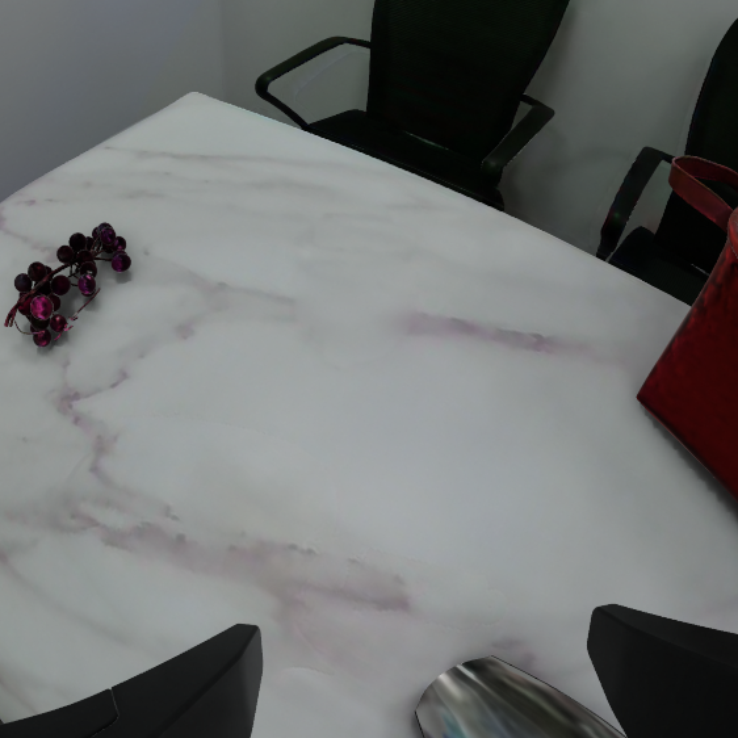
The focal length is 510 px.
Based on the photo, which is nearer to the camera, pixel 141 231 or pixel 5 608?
pixel 5 608

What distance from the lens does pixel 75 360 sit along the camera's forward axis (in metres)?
0.37

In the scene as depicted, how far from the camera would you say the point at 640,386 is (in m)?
0.41

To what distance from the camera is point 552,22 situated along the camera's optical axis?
804 millimetres

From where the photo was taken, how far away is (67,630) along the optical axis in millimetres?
255

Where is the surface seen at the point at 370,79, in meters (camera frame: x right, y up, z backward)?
(0.006, 0.683, -1.065)

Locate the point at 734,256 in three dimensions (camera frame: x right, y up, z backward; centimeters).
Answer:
(24.9, 6.7, -27.7)

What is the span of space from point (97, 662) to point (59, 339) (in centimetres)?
26.6

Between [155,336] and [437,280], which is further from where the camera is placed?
[437,280]

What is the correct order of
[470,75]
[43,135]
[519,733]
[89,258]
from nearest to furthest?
[519,733], [89,258], [470,75], [43,135]

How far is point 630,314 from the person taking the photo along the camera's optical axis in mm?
464

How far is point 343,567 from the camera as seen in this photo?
307 millimetres

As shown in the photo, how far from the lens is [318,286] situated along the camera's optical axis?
44.6cm

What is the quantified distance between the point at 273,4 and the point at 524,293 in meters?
1.36

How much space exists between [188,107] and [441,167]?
0.65 m

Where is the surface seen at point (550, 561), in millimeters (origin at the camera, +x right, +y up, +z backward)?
(123, -135, -318)

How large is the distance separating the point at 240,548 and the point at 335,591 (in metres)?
0.07

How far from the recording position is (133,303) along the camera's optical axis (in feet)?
1.36

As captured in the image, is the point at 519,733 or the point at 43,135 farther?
the point at 43,135

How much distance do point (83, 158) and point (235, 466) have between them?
478 millimetres

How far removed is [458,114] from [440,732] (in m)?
1.12

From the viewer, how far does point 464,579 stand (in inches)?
12.15

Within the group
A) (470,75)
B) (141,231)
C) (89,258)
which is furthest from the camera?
(470,75)
